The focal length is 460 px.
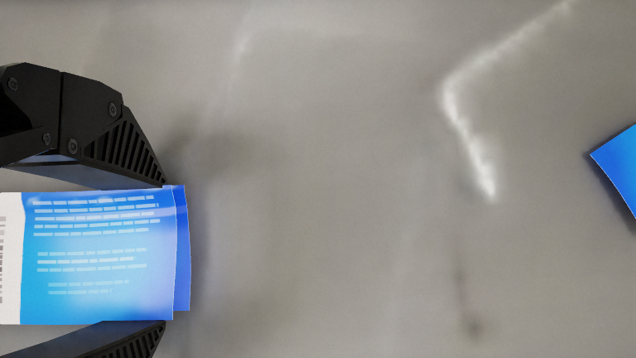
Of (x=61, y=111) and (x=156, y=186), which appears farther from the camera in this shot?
(x=156, y=186)

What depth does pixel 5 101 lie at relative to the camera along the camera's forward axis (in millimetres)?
108

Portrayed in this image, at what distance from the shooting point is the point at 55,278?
7.63 inches

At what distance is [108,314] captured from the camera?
19.1 cm

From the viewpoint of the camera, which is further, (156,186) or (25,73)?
(156,186)

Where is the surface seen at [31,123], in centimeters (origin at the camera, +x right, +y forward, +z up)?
(-7.2, 11.4, 1.4)

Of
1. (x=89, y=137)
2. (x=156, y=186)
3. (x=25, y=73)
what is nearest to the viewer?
(x=25, y=73)

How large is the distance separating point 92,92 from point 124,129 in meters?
0.022

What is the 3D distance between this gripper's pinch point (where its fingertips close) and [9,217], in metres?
0.059

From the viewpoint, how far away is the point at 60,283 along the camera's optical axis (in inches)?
7.62

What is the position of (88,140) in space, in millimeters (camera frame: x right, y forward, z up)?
(-70, 139, 12)

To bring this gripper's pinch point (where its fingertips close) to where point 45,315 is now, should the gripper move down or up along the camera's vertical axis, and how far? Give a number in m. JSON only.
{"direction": "down", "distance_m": 0.025}

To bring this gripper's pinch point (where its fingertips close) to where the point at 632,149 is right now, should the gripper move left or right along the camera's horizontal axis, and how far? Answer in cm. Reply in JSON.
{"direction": "right", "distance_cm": 21.6}

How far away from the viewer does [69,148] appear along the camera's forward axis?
12.9cm

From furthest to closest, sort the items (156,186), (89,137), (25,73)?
(156,186), (89,137), (25,73)

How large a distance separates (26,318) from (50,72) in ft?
0.408

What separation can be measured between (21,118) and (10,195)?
0.105 m

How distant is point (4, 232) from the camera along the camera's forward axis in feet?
0.650

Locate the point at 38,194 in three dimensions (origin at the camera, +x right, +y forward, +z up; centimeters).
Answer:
(-12.1, 19.7, -0.7)

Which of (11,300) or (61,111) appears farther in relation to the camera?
(11,300)

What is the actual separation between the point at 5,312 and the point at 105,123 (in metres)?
0.108

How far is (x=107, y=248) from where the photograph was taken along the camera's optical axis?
194 mm

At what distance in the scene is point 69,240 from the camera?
0.196m

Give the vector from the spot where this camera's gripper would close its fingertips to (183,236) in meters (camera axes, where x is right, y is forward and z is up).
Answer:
(0.017, 0.007, 0.007)

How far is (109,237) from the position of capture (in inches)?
7.67

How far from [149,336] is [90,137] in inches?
3.25
